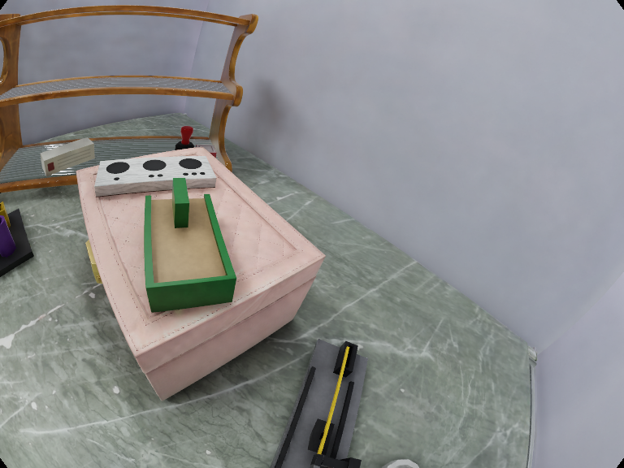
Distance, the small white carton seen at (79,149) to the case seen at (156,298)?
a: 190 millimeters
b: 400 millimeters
b: 400 millimeters
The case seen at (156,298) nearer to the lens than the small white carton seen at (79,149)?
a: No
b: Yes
b: Yes
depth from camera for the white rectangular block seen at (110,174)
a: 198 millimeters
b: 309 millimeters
a: 198 millimeters
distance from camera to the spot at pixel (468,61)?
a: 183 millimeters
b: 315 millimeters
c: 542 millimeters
b: 315 millimeters
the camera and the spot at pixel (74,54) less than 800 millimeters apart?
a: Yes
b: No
a: Yes
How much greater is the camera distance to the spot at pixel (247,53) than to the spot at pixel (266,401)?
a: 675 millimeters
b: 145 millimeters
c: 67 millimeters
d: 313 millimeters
d: 313 millimeters
